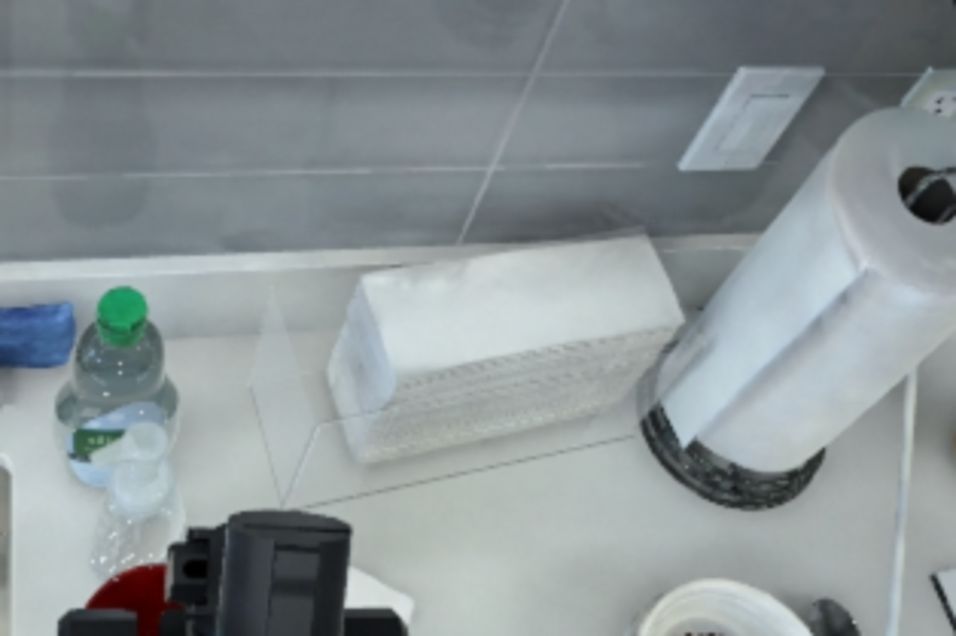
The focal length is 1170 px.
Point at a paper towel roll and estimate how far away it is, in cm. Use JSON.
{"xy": [796, 302], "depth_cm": 77.5}
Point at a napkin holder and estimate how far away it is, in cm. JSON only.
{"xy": [309, 476], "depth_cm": 84.3}
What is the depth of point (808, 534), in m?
0.968
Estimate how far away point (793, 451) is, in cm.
91.0
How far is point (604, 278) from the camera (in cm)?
87.3
